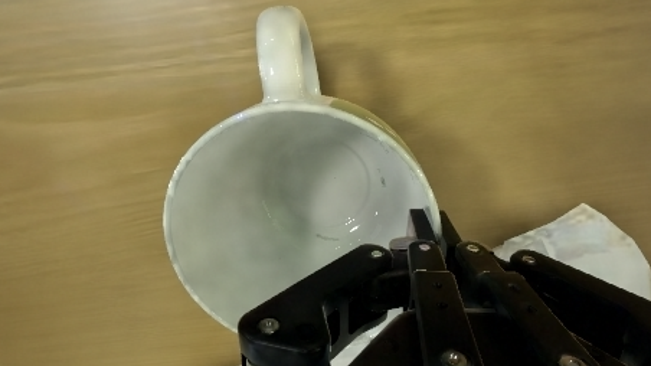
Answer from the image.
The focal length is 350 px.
What lateral offset separates the point at x=92, y=340 from the gripper's fingertips?
Options: left: 25.5 cm | right: 25.5 cm
left: 25.5 cm

Advance the TCP 8 cm along its approach direction: would it remain short of the point at x=147, y=42?
Options: No | Yes
No

What lateral offset separates the point at x=147, y=42 from the gripper's fingertips?
Options: left: 15.4 cm | right: 15.4 cm
left: 15.4 cm

Quick one: in the hand's frame, is the point at x=92, y=340 up or down from the tool line, and how far?
Options: up: 13.8 cm | down: 13.8 cm
down: 13.8 cm

